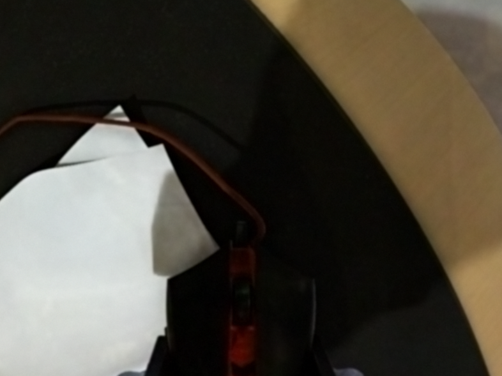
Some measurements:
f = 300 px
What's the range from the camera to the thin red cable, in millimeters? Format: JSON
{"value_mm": 147}
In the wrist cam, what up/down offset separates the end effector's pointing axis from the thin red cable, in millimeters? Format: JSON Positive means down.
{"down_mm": -91}
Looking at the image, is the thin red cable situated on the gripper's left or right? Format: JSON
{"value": "left"}
